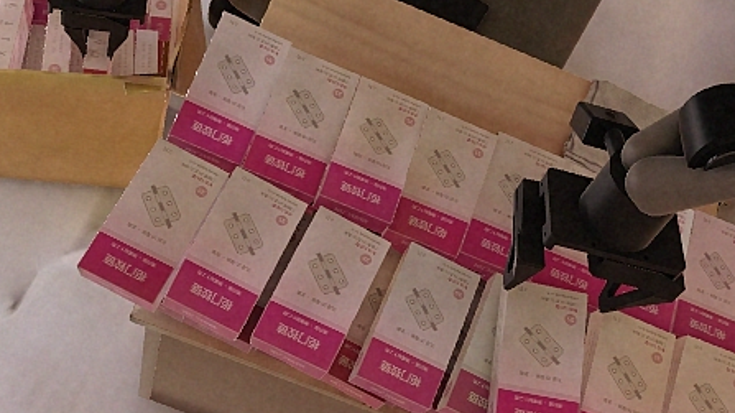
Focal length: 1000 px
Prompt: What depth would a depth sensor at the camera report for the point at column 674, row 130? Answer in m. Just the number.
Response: 0.645

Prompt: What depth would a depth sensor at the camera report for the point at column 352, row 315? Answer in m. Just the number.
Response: 0.802

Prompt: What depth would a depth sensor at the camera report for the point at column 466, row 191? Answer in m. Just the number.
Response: 0.865

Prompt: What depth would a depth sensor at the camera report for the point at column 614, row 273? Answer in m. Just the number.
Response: 0.693

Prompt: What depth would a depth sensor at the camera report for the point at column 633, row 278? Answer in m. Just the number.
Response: 0.698

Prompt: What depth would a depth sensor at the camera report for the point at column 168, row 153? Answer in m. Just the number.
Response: 0.818

